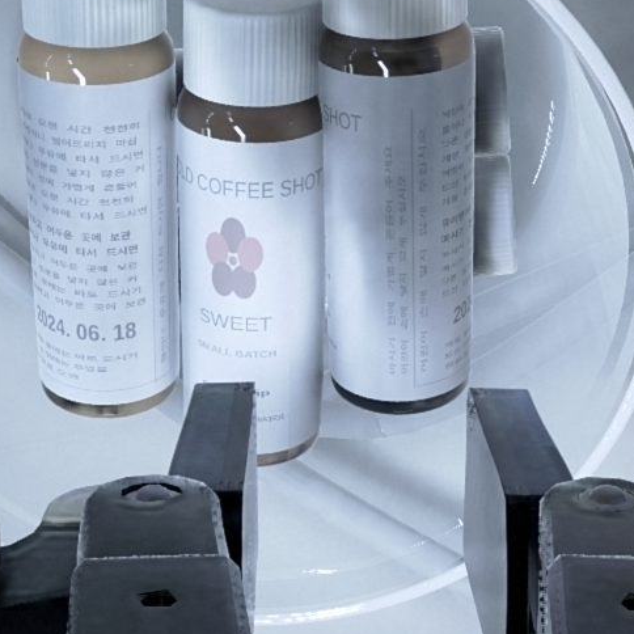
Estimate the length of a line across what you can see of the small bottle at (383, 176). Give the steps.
True size ≈ 2.3 cm
Opposite edges: (323, 176), (474, 176)
Size in the image = 474 - 323 = 151 px
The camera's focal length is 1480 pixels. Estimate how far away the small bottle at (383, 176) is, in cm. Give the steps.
Depth = focal length · true size / size in the image = 1480 · 2.3 / 151 = 22.5 cm
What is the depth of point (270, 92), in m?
0.215
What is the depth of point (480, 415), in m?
0.158
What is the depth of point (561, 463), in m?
0.145
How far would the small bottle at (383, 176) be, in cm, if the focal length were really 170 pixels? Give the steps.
Depth = focal length · true size / size in the image = 170 · 2.3 / 151 = 2.6 cm
